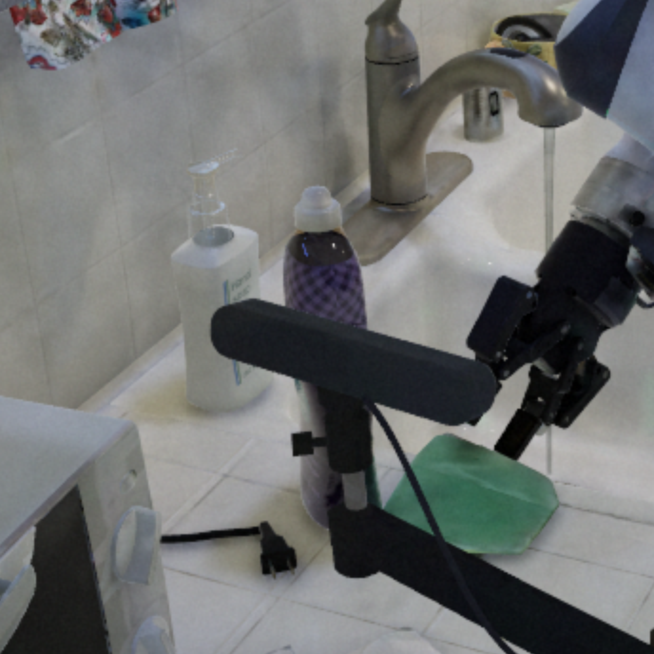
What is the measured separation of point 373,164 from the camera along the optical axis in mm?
1619

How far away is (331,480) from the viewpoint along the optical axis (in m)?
1.148

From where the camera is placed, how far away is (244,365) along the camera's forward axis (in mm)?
1334

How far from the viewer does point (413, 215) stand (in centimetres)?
162.0

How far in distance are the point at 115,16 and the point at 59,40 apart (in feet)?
0.206

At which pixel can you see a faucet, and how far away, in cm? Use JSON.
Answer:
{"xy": [394, 120], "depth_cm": 158.0}

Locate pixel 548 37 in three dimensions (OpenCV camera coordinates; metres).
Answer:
(0.256, -0.335, 1.949)

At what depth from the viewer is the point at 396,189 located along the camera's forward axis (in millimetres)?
1617

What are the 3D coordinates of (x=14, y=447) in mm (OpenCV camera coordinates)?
(-169, 65, 928)

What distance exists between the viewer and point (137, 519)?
946 mm

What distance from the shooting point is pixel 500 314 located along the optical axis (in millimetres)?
1206

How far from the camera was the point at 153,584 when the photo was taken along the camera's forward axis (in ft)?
3.224
